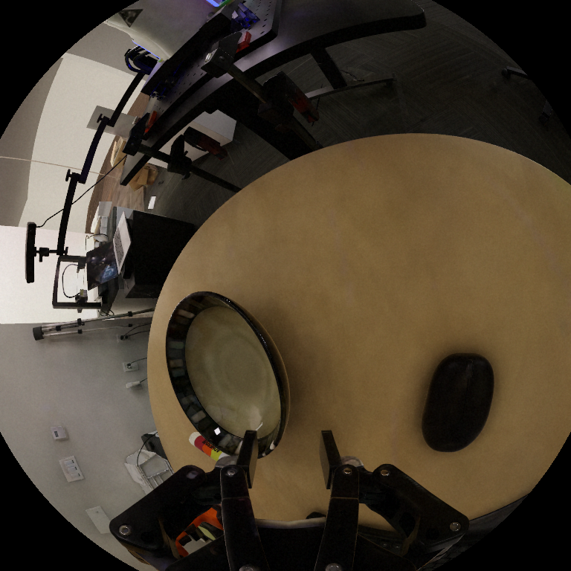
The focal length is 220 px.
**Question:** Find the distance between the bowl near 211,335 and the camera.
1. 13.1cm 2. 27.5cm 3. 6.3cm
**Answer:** 2.

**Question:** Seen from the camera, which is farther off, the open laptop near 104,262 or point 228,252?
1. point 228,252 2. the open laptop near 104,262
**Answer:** 2.

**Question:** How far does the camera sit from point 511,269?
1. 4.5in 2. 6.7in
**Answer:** 1.

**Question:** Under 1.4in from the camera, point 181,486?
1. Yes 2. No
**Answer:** 2.

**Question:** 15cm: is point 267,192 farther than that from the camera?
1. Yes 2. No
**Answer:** 1.

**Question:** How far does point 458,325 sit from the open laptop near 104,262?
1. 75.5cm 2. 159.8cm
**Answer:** 2.

